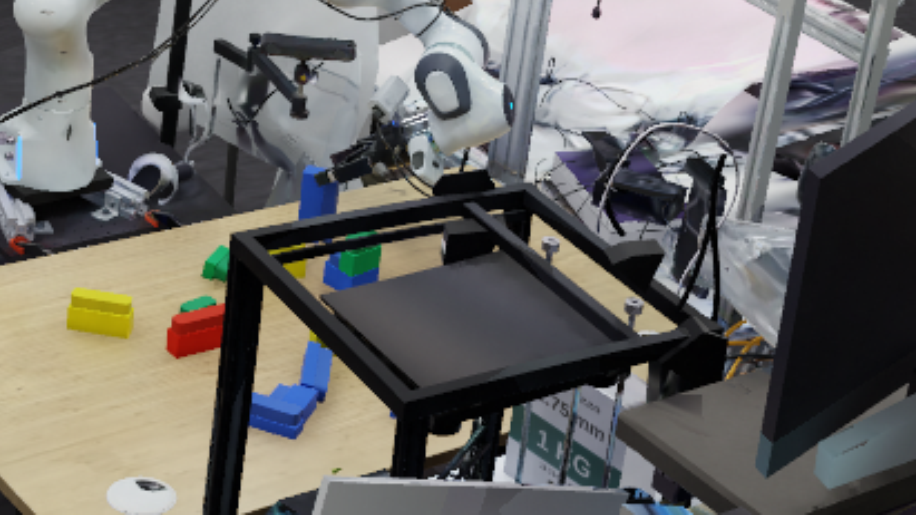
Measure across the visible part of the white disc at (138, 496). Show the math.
Actual size ≈ 8.9 cm
Edge pixels: (109, 496), (175, 496)
Apparent size = 175 − 109 = 66 px
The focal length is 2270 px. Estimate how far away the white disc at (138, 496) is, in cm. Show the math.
Distance from the camera = focal length × actual size ÷ apparent size = 2270 × 8.9 ÷ 66 = 306.1 cm
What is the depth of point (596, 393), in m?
2.940
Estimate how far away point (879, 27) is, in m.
3.691
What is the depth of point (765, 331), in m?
3.087
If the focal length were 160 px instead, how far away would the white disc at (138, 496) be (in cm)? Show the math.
Distance from the camera = focal length × actual size ÷ apparent size = 160 × 8.9 ÷ 66 = 21.6 cm
